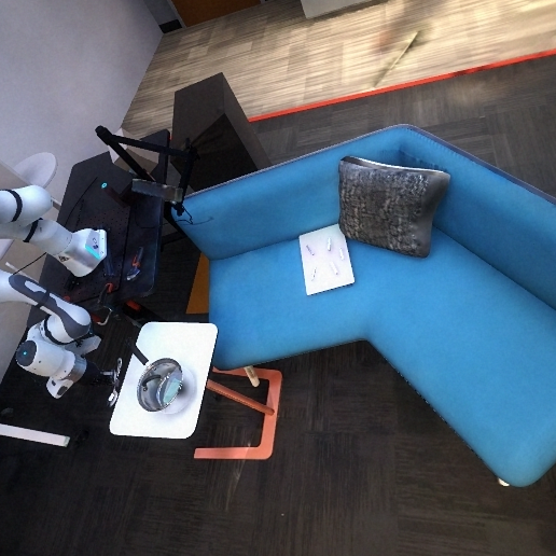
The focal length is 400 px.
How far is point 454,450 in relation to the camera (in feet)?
5.18

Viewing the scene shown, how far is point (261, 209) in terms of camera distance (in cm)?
164.4

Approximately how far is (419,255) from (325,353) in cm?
72.1

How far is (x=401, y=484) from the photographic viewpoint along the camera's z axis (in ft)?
5.24

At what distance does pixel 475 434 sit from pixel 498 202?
71.8cm

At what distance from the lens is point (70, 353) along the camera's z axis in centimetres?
124.4

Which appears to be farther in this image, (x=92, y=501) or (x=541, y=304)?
(x=92, y=501)

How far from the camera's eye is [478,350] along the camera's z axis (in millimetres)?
1285

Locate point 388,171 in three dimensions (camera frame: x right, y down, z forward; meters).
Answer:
(0.396, -0.382, 1.381)

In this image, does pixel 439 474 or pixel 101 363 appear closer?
pixel 439 474

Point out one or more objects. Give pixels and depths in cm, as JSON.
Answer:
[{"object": "thin rectangular board", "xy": [325, 269], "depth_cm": 163.8}, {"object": "black handled steel pot", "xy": [189, 390], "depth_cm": 137.9}, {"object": "dark grey pillow", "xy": [404, 209], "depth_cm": 138.5}]

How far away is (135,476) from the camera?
203.8 centimetres

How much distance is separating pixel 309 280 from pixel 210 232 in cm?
48.4

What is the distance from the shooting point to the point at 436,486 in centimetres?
154.8

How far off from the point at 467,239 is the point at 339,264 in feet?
1.61

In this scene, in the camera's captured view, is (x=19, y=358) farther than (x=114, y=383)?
No

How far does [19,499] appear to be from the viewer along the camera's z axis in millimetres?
2222

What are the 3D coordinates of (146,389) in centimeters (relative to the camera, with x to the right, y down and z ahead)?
(-43.0, 36.1, 135.1)
